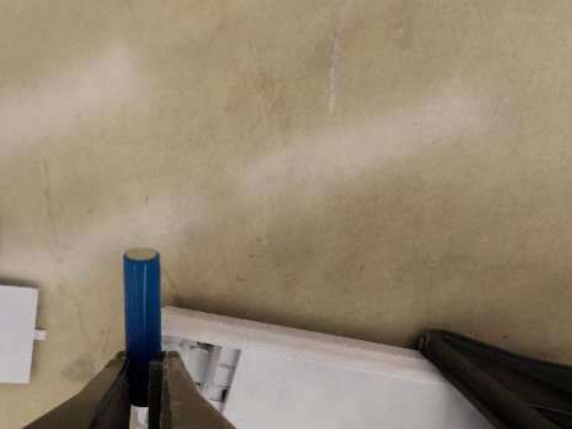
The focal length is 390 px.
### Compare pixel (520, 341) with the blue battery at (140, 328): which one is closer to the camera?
The blue battery at (140, 328)

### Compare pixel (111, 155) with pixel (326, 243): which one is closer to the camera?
Pixel (111, 155)

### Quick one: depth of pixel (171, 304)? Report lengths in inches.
6.2in

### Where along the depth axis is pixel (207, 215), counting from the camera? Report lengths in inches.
5.7in

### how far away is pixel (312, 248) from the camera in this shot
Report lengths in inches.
6.4in

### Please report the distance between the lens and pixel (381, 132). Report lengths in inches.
5.8in

